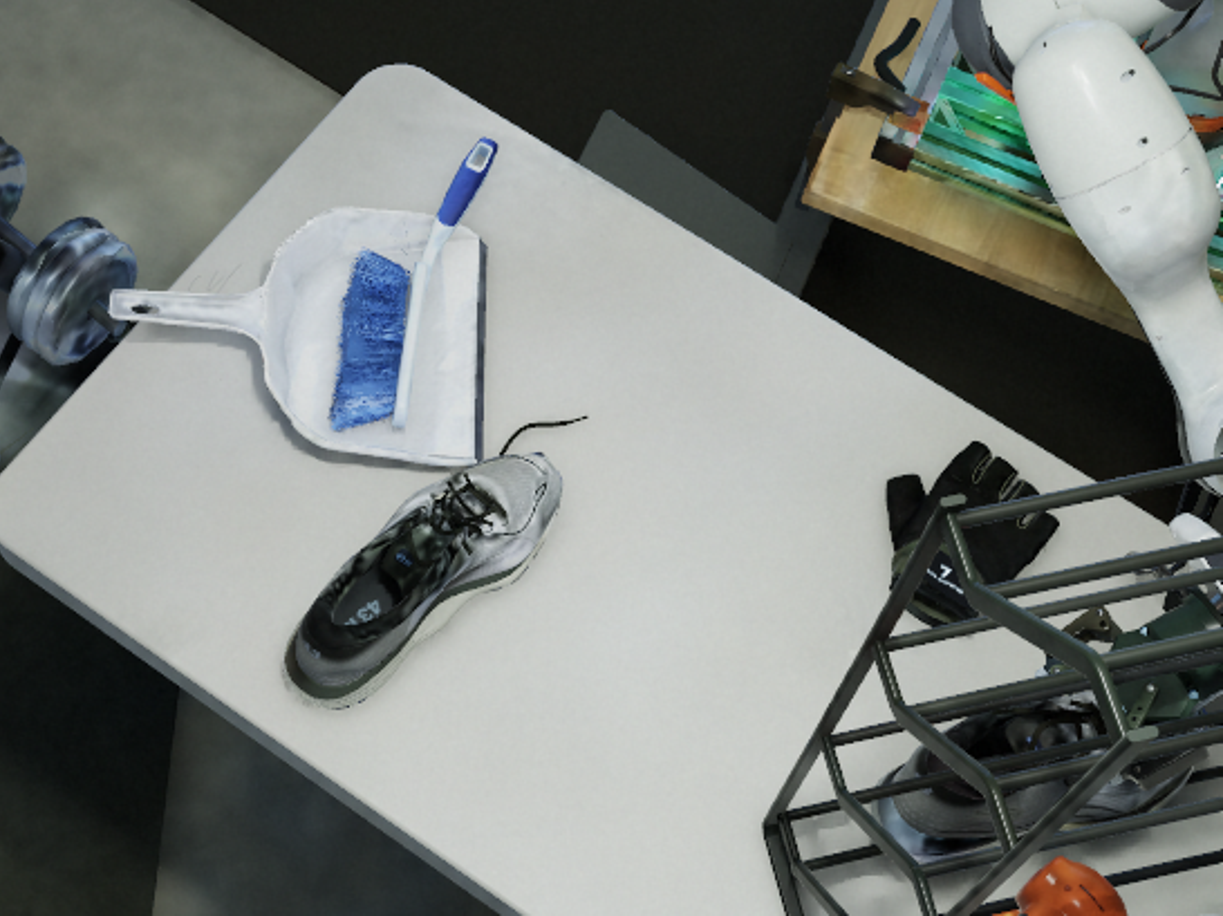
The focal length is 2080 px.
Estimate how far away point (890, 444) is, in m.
1.86
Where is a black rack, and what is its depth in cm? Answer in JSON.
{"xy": [959, 764], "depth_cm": 117.0}
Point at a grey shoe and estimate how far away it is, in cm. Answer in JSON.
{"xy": [404, 578], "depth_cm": 169.3}
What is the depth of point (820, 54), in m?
3.10
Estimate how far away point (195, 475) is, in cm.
181.2
